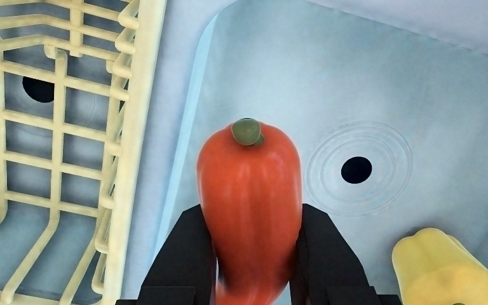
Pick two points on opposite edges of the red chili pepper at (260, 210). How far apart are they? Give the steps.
Physical size ≈ 2.6 cm
Edge pixels: (202, 213), (301, 209)
Size in the image = √((301 - 202)² + (213 - 209)²) = 99 px
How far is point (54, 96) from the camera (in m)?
0.187
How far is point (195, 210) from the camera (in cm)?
11.7
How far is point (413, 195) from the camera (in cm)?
22.9
